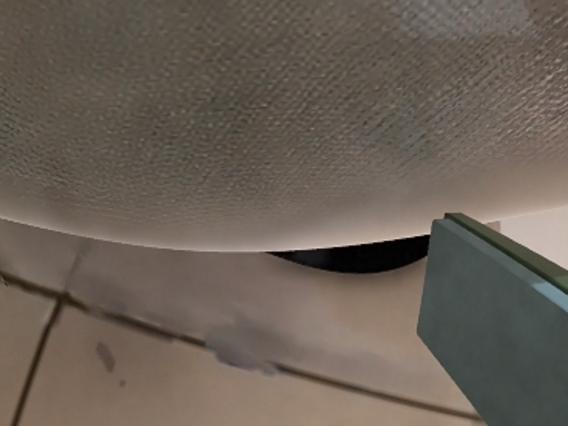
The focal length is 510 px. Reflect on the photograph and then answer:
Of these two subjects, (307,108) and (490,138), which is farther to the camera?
(490,138)

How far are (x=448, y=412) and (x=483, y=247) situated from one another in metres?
0.141

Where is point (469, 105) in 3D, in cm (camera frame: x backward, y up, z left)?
(-6.8, 1.5, -2.6)

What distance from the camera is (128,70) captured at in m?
0.049

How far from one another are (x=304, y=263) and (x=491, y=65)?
14.2cm

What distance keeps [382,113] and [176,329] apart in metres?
0.144

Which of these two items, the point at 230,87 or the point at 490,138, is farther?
the point at 490,138

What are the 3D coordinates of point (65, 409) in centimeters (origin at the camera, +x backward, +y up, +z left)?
(-16.8, -7.4, 8.0)

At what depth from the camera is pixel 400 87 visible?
59 millimetres

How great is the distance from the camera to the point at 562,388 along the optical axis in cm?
5.0

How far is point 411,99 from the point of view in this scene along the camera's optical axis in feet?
0.205

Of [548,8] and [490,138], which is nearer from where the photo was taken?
[548,8]

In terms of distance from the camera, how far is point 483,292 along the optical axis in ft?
0.228

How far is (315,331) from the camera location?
0.629 feet

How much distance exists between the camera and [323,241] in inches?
4.45

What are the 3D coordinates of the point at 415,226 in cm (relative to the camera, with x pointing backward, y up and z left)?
(-11.5, -0.3, -3.1)

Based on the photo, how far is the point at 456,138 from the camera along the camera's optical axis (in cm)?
7.6

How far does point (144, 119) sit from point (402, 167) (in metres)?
0.042

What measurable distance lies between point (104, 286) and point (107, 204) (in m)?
0.123

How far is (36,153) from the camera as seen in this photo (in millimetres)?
61

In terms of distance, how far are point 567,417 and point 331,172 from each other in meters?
0.046
